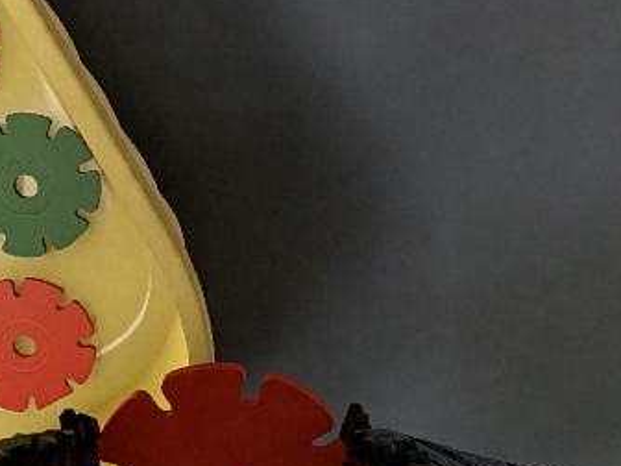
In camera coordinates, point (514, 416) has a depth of 19 centimetres.
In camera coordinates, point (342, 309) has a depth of 18 centimetres.
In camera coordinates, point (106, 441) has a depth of 9 centimetres.
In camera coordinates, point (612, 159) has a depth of 18 centimetres.
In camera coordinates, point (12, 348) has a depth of 17 centimetres.
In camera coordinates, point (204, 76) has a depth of 17 centimetres.
